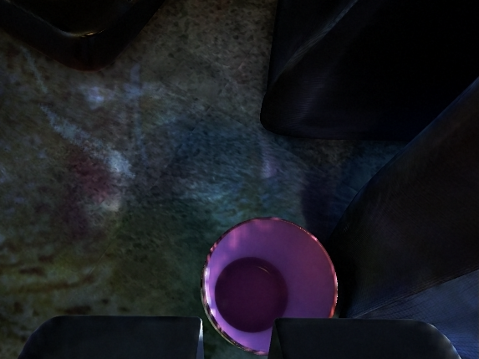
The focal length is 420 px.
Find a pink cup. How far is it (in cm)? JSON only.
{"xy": [238, 263], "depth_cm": 32.0}
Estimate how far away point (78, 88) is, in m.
0.385
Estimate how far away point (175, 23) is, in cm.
41.1
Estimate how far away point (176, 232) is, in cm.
34.8
